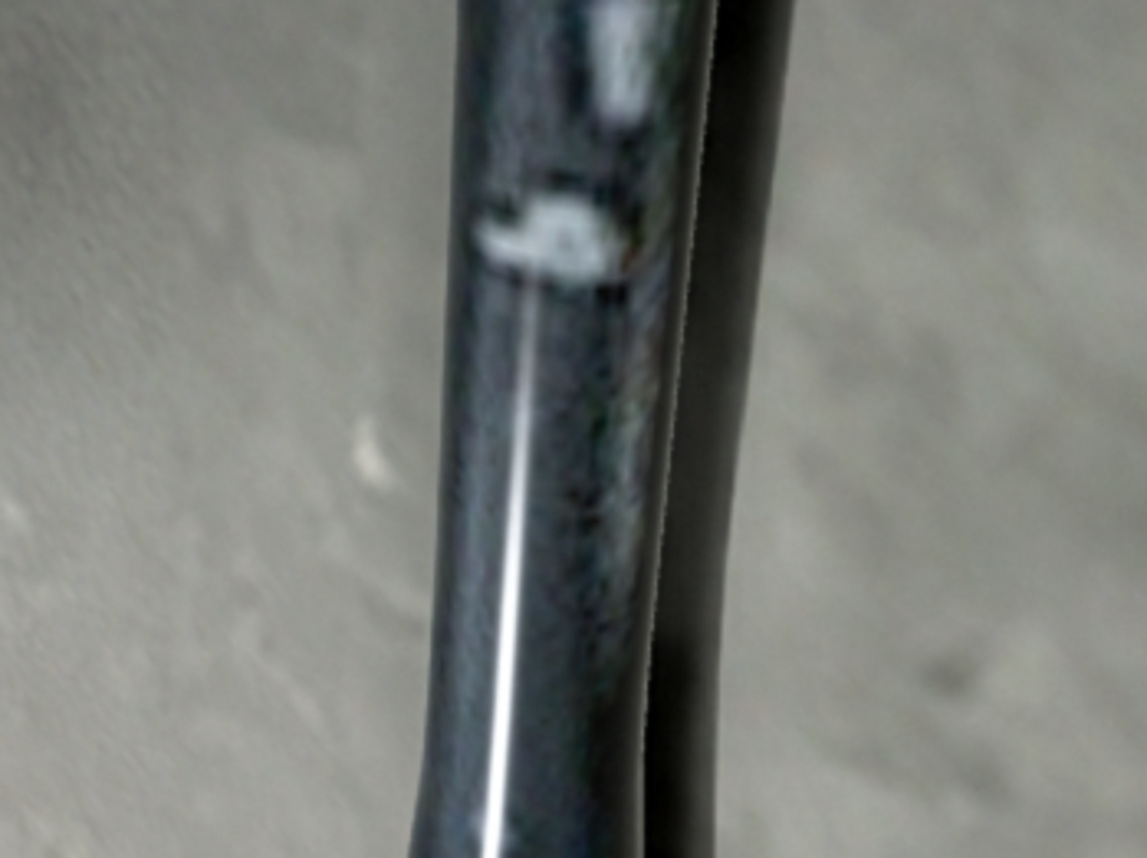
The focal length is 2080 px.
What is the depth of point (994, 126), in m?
0.169
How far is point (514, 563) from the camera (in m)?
0.184
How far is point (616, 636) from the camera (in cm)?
19.0
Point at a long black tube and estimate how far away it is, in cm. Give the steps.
Position in the image: (589, 317)
Endpoints: (444, 294), (686, 309)
Size in pixels = √((686 - 444)² + (309 - 294)²) = 242 px
Physical size ≈ 2.1 cm
Depth = focal length · physical size / size in pixels = 2080 · 2.1 / 242 = 18.0 cm
